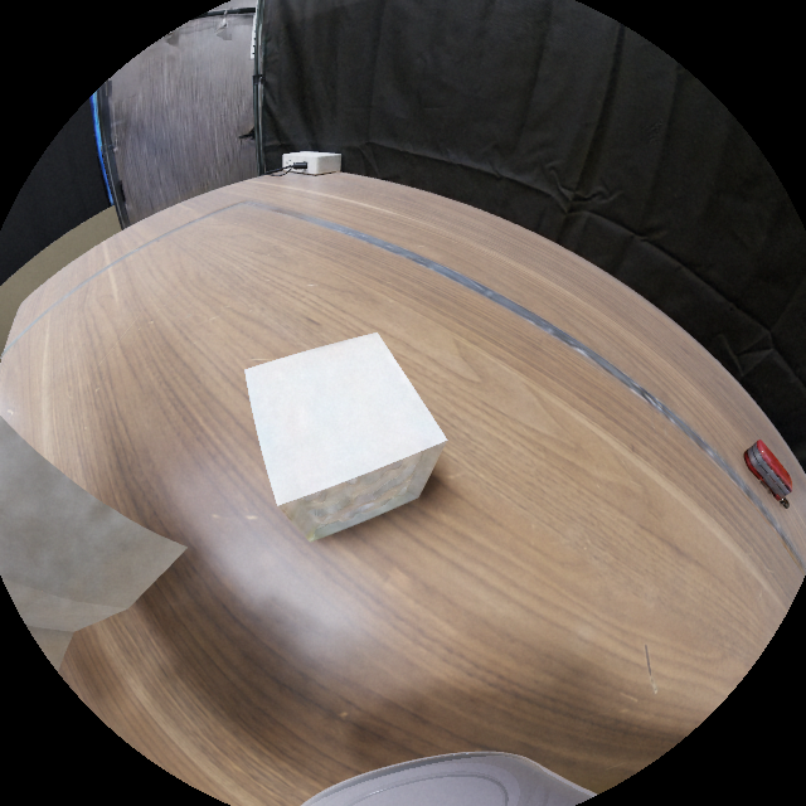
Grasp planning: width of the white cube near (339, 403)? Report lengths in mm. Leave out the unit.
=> 52
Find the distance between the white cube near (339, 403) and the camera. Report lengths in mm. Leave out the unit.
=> 93
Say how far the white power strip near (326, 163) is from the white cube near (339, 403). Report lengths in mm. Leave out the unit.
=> 667
